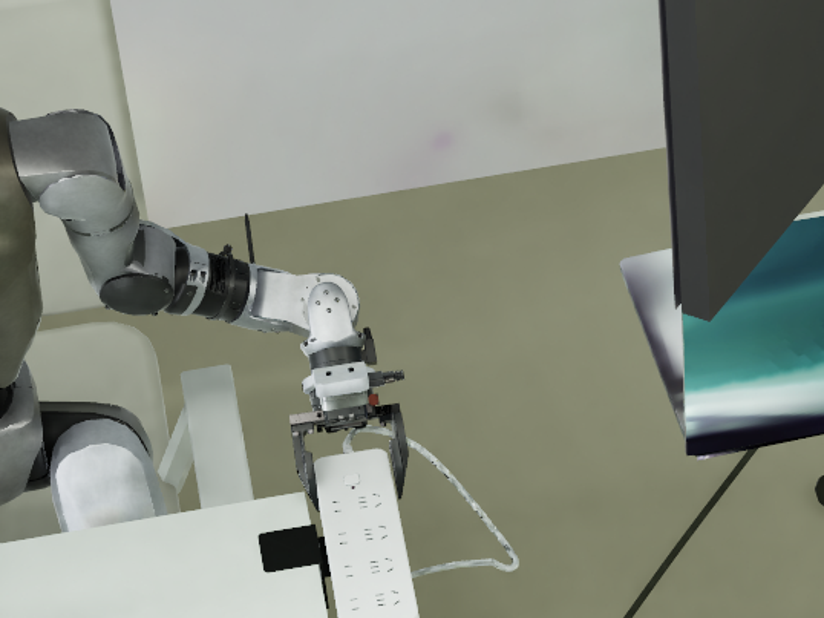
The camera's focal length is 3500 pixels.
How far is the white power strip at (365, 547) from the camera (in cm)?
309.1
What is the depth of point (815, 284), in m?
2.903
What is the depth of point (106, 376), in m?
3.674
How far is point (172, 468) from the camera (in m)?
3.537
